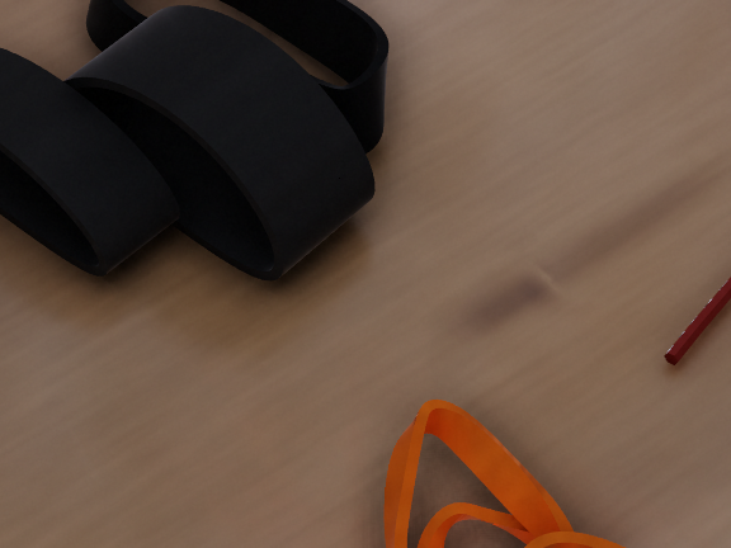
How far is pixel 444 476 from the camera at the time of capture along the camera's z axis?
1.356 feet

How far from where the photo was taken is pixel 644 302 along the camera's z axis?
43.7cm

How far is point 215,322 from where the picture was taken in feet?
1.417

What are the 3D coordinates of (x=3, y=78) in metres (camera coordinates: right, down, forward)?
(-0.057, -0.031, 0.441)

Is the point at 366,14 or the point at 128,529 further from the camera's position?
the point at 366,14

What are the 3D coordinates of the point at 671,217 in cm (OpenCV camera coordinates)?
(4.9, -0.9, 44.9)

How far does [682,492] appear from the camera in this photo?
1.353ft

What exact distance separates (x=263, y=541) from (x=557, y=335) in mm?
60

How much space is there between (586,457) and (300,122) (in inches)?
2.68

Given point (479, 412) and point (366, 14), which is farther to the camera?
point (366, 14)

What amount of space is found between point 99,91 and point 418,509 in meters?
0.093

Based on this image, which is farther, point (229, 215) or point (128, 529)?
point (229, 215)

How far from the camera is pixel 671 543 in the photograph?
40.6 centimetres

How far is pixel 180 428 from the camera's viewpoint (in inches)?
16.46

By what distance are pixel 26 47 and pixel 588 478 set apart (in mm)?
127

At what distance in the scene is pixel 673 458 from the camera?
0.417 m

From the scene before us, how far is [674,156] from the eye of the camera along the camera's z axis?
0.458m

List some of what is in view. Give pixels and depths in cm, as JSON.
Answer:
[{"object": "orange rubber band", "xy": [435, 533], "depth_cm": 39.3}, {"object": "orange rubber bands", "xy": [451, 429], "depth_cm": 39.5}, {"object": "black rubber band", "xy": [74, 166], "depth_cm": 43.1}]
